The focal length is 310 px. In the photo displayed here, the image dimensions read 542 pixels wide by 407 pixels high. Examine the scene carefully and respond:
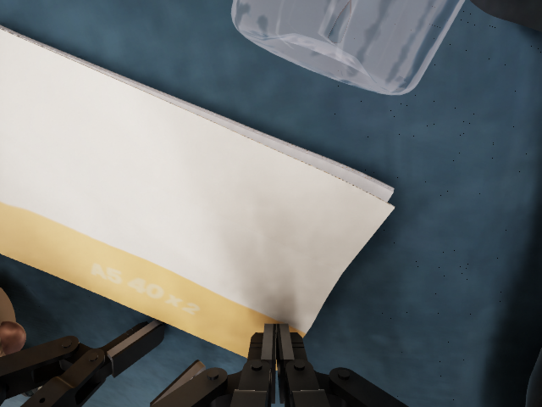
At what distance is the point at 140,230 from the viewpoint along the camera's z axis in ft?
0.57

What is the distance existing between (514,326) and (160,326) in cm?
20.6

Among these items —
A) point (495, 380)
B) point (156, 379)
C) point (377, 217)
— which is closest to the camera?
point (377, 217)

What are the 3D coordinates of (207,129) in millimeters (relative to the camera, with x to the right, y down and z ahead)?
(-27, -31, 132)

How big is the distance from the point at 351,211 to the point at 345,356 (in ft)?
0.36

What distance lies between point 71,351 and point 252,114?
177mm

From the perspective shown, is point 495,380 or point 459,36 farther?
point 495,380

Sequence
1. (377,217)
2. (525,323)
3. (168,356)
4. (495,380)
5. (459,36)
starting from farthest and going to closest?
(168,356)
(495,380)
(525,323)
(377,217)
(459,36)

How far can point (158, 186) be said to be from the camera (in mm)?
158

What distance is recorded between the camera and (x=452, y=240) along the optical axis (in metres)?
0.14

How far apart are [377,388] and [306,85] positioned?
0.12 metres

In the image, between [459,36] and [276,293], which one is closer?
[459,36]

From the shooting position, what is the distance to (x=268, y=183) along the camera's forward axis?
0.14m

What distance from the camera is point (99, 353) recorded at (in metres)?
0.19

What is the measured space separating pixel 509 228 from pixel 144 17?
0.568 feet

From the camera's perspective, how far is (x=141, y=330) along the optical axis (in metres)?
0.21

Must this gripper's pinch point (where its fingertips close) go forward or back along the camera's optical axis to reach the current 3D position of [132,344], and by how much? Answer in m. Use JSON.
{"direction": "forward", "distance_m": 0.025}

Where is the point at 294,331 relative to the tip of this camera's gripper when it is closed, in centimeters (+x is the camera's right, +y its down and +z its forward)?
(1.1, -0.5, 0.8)

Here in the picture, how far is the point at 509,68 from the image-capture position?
104 millimetres

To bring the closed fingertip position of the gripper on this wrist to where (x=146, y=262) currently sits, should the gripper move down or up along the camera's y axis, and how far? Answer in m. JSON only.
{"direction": "up", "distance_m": 0.044}

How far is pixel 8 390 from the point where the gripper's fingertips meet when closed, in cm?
15.5

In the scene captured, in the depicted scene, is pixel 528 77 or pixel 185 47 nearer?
pixel 528 77

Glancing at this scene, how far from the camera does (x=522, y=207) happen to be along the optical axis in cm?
12.4

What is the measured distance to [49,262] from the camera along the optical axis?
0.21 metres

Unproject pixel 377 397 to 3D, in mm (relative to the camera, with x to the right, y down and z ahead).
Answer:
(41, 74, 119)

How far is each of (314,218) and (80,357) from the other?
0.556ft

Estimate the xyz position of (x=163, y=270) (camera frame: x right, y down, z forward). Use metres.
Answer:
(-0.065, 0.040, 0.187)
